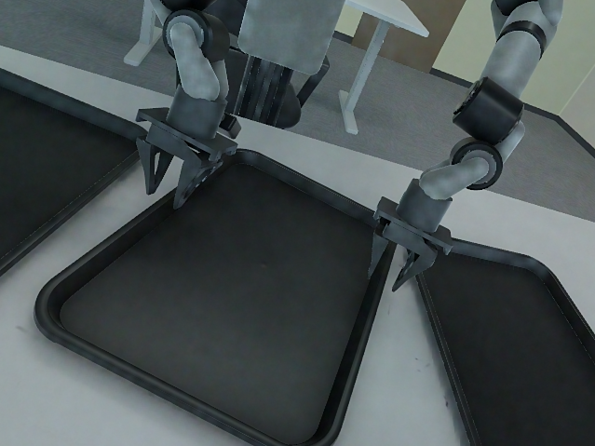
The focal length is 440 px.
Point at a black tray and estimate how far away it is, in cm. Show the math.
Pixel: (223, 313)
Edge pixels: (120, 228), (364, 354)
Apparent size = √((364 - 120)² + (354 - 228)²) = 275 px
True size ≈ 30.6 cm
Depth = focal length · true size / apparent size = 440 · 30.6 / 275 = 49.0 cm
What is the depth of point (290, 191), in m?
0.702
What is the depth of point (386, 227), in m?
0.531
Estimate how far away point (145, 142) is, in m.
0.493
